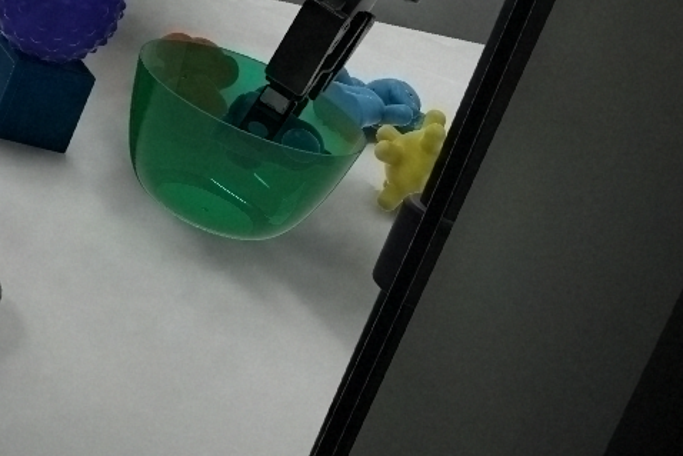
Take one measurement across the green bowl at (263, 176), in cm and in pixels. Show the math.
Real span: about 13.5 cm
Edges: (131, 93), (327, 196)
Span in pixels = sqrt((327 - 131)^2 + (196 - 93)^2) = 221 px
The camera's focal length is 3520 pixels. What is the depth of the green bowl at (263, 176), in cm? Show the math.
Distance = focal length * real span / span in pixels = 3520 * 13.5 / 221 = 215.0 cm
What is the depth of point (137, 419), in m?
1.86
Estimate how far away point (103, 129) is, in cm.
227.3
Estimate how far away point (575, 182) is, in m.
1.18
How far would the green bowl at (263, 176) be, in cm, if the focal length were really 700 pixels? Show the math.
Distance = focal length * real span / span in pixels = 700 * 13.5 / 221 = 42.8 cm
